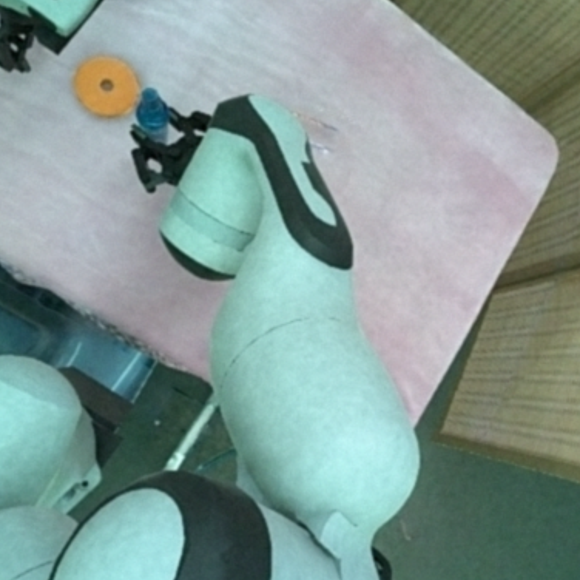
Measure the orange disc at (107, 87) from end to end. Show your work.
Physical size: about 9.0 cm
Edge pixels: (107, 57), (107, 117)
Size in pixels = 117 - 57 = 60 px
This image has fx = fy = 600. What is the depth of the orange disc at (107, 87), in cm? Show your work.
Distance = focal length * physical size / size in pixels = 600 * 9.0 / 60 = 90.0 cm
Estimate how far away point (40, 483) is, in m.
0.490
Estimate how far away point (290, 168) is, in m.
0.481
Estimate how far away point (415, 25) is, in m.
1.055
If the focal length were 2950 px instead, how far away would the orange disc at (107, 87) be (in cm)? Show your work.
Distance = focal length * physical size / size in pixels = 2950 * 9.0 / 60 = 442.5 cm
